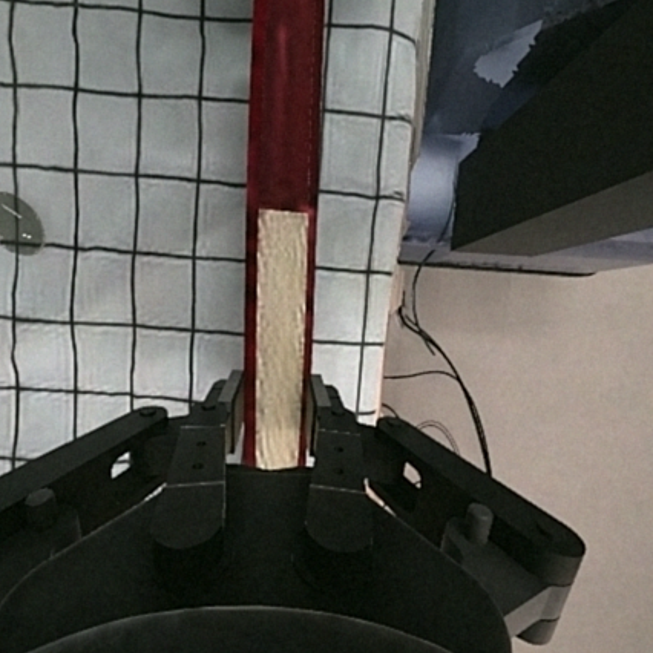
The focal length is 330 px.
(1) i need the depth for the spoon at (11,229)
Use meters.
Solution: approximately 0.196 m
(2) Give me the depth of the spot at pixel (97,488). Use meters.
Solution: approximately 0.078 m
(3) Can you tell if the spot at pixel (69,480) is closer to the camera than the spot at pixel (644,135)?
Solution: yes
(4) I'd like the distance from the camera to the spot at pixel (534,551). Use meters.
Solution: approximately 0.069 m
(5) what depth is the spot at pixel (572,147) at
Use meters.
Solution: approximately 0.358 m
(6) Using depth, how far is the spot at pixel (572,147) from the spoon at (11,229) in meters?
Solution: approximately 0.469 m
